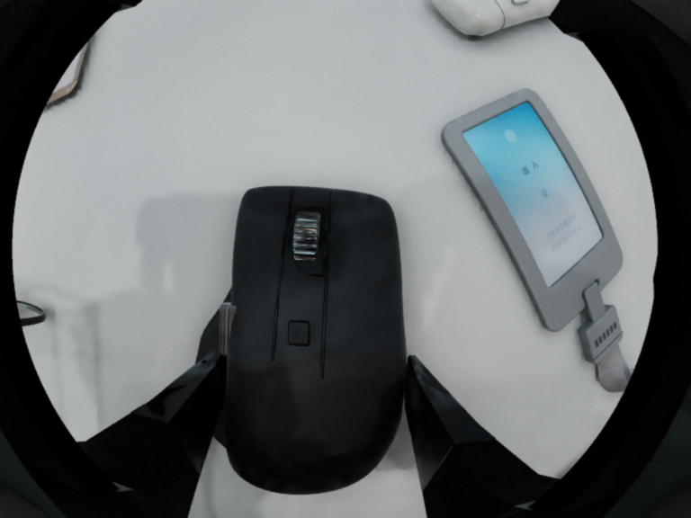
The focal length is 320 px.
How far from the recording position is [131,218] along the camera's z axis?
12.9 cm

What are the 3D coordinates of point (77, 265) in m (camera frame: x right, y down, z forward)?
(-0.137, 0.003, 0.126)

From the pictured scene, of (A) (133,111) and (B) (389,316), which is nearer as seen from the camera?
(B) (389,316)

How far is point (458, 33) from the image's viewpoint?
142mm

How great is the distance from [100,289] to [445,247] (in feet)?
0.540

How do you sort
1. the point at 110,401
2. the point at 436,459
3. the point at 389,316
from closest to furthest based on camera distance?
the point at 436,459 < the point at 389,316 < the point at 110,401

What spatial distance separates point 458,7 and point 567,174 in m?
0.104

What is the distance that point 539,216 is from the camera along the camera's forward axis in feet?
0.440

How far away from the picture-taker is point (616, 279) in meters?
0.138

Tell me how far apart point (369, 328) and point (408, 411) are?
3.5 centimetres

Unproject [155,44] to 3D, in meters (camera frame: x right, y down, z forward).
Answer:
(-0.109, -0.123, 0.134)

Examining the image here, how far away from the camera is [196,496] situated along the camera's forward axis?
122 millimetres

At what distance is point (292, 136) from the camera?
0.441 feet

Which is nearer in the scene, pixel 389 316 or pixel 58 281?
pixel 389 316

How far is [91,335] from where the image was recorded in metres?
0.125

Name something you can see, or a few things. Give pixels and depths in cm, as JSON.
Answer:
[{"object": "grey lanyard", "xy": [502, 138], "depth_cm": 13.5}]

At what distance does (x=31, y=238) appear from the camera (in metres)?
0.125

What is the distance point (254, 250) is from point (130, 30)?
18.1 centimetres
